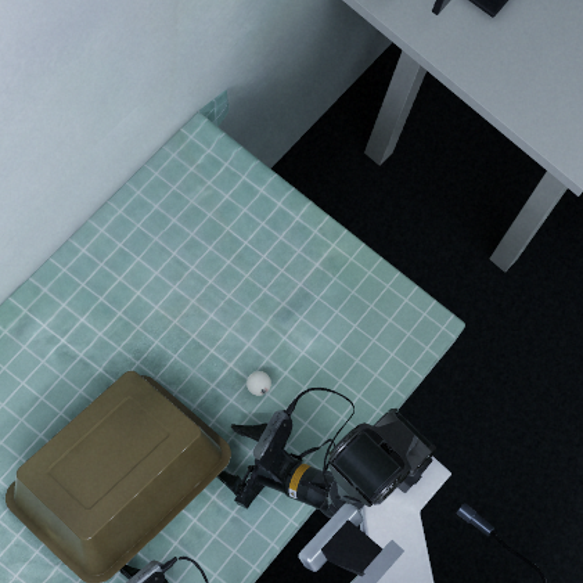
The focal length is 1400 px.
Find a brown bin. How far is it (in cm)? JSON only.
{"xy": [129, 496], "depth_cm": 208.1}
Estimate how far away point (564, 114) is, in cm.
259.8
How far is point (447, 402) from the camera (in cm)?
313.3
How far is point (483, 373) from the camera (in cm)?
317.1
